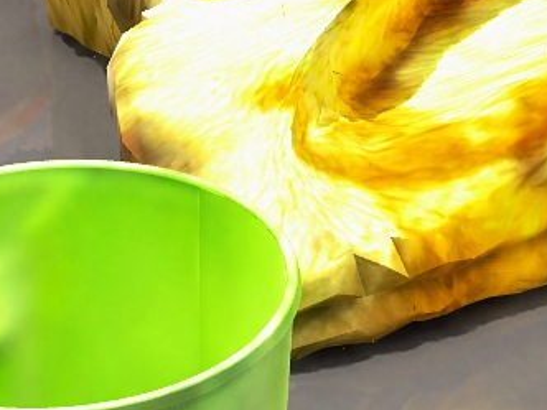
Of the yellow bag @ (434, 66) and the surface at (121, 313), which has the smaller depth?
The surface at (121, 313).
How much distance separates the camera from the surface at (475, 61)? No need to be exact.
About 92 centimeters.
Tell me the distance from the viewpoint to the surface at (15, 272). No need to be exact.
About 75 centimeters.
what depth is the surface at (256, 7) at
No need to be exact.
About 90 centimeters.
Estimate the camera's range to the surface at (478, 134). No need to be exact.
About 89 centimeters.
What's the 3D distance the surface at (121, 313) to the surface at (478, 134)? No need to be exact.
About 16 centimeters.
